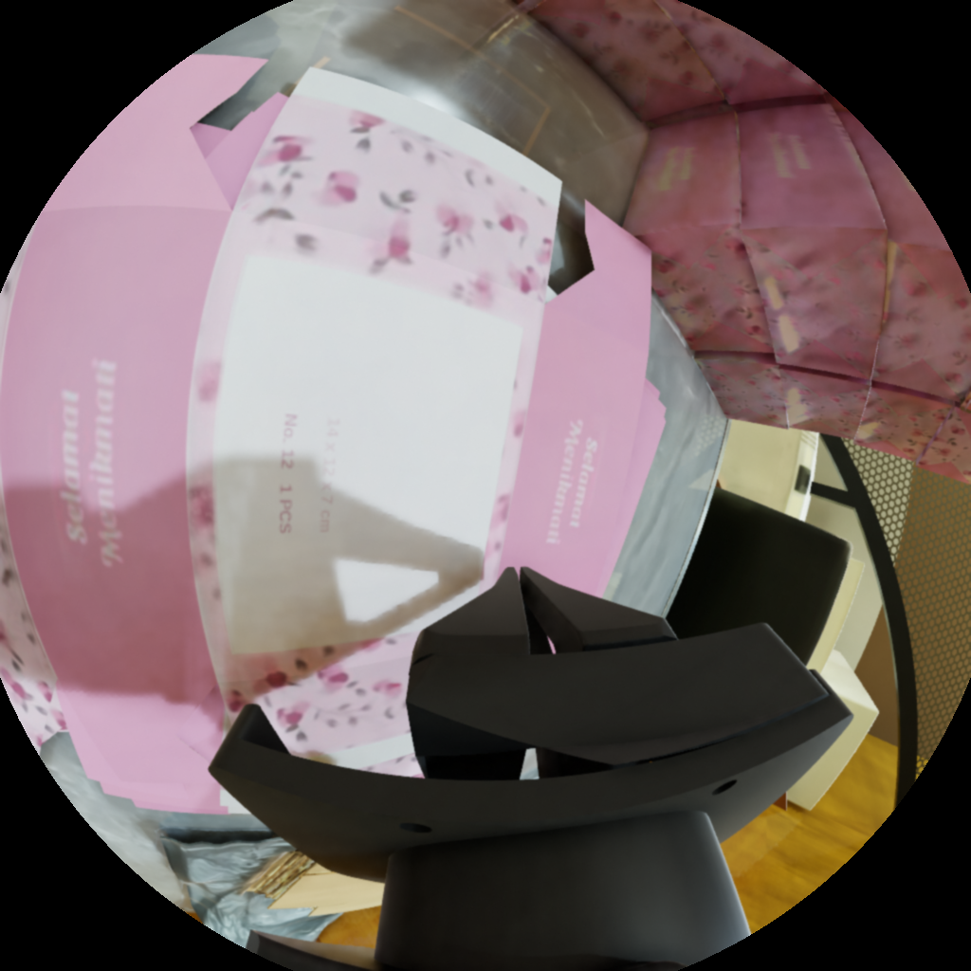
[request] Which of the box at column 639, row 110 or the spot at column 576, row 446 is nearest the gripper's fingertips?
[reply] spot at column 576, row 446
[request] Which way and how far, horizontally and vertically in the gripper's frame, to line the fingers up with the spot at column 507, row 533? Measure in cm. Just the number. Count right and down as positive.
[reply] [-0.3, -1.4]
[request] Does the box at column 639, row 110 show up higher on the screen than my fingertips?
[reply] Yes.
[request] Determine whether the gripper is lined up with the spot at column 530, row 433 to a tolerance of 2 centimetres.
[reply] No.
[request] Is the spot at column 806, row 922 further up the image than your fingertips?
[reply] No.
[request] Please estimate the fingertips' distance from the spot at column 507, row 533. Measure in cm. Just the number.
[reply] 2.0
